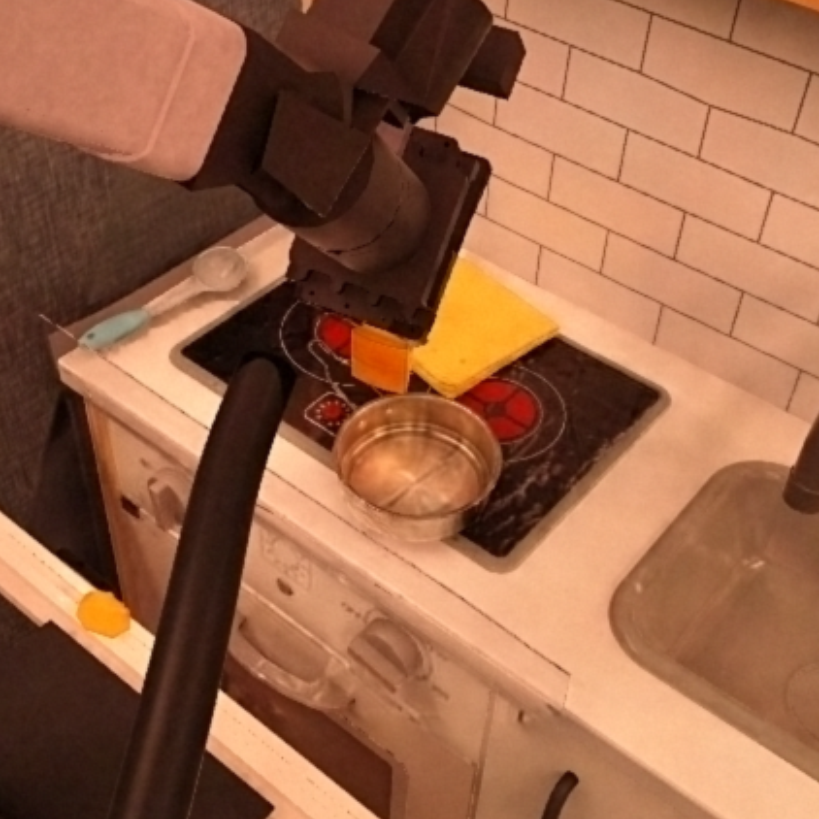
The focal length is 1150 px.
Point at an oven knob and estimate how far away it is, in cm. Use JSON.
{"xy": [398, 666], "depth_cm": 66.7}
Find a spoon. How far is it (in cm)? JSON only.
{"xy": [228, 266], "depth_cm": 82.2}
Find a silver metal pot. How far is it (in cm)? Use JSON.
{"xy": [420, 457], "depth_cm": 69.7}
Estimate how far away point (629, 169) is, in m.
0.728
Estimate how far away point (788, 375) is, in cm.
73.5
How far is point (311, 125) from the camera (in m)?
0.416
